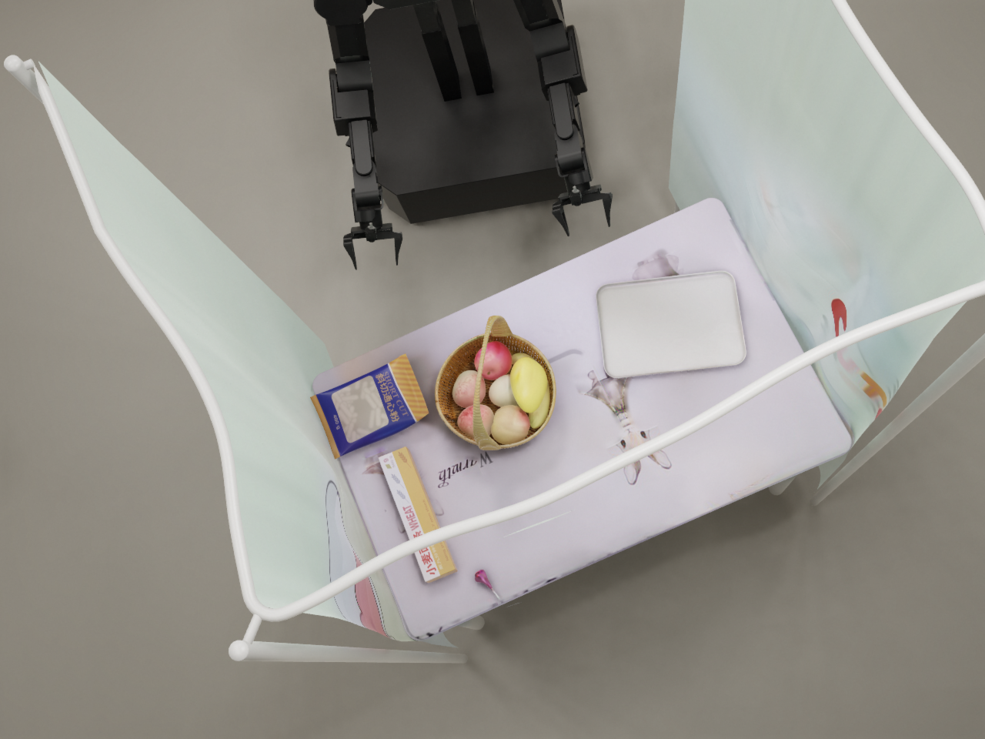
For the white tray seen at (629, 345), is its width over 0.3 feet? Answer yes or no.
yes

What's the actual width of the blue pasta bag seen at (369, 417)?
It measures about 0.5 feet.

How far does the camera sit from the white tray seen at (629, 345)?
7.8 feet from the camera.

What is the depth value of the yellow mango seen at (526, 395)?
That's 7.4 feet.

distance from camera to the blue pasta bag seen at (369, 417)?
Maybe 7.7 feet.

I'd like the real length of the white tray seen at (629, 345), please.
It's about 1.0 feet long.

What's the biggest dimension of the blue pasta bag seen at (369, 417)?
I make the blue pasta bag seen at (369, 417) about 0.7 feet.

